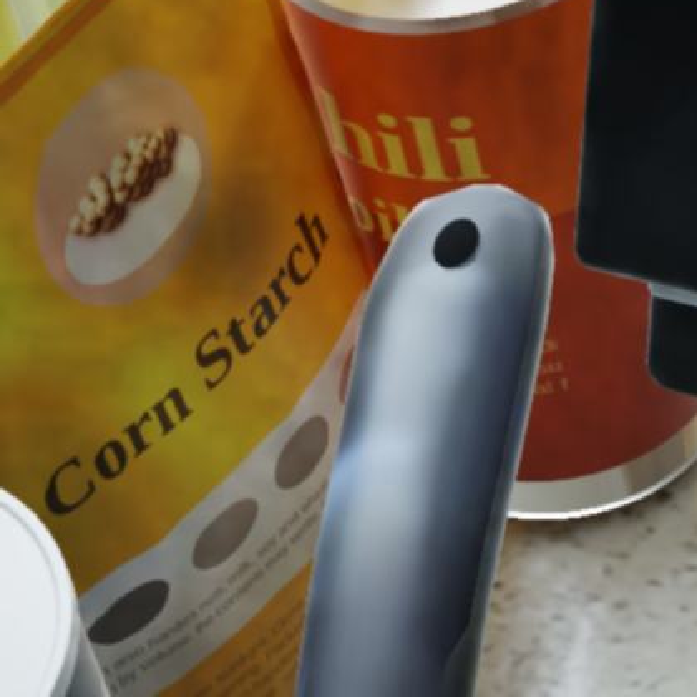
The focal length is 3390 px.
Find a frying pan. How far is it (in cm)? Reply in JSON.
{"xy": [443, 297], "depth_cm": 51.1}
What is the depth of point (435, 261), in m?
0.52
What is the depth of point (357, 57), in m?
0.61
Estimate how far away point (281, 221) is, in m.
0.62
